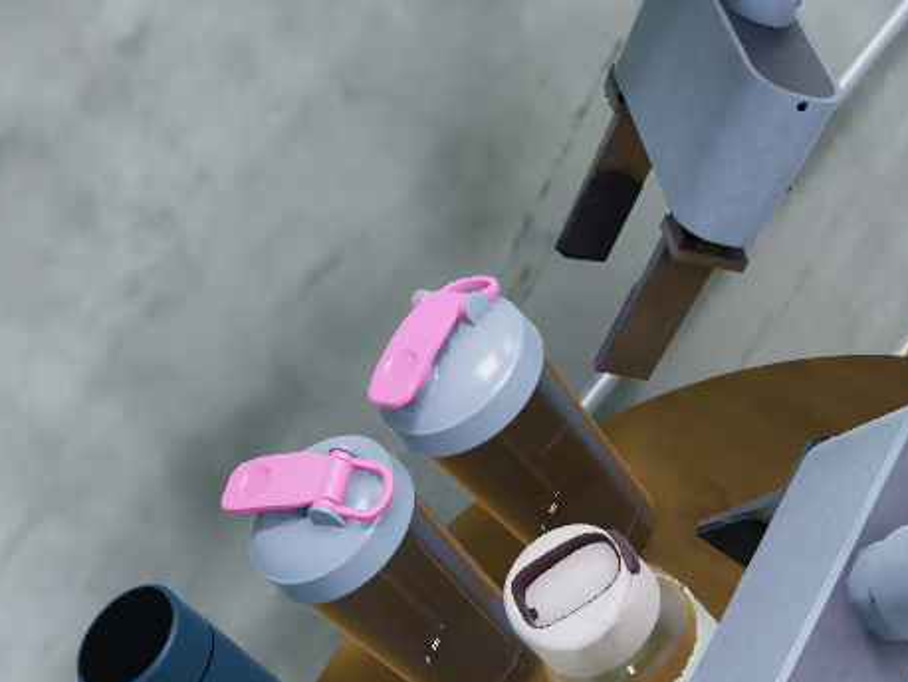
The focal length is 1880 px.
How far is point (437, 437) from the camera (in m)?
0.971
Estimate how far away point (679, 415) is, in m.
1.122
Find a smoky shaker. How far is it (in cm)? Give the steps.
Location: (550, 464)
Edge pixels: (509, 529), (608, 440)
Size in pixels = sqrt((608 - 509)^2 + (529 - 440)^2) = 133 px
Real size: about 7.4 cm
Depth = focal length * real size / size in pixels = 1880 * 7.4 / 133 = 104.6 cm
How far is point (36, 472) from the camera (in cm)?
128.4
